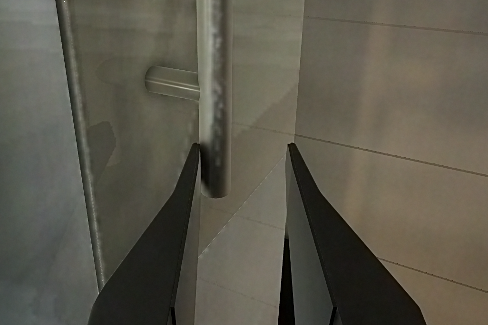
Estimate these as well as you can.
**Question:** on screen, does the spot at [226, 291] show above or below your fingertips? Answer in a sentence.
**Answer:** The spot at [226, 291] appears below the fingertips in the picture.

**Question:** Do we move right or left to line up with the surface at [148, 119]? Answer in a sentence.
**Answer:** To bring the tool in line with the surface at [148, 119], nudge it left.

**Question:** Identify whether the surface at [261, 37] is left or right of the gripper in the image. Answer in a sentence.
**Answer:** The side of the gripper that the surface at [261, 37] is on is the right.

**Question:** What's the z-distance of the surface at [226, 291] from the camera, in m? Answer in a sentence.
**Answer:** Looking through the camera, the surface at [226, 291] is about 0.298 metres away.

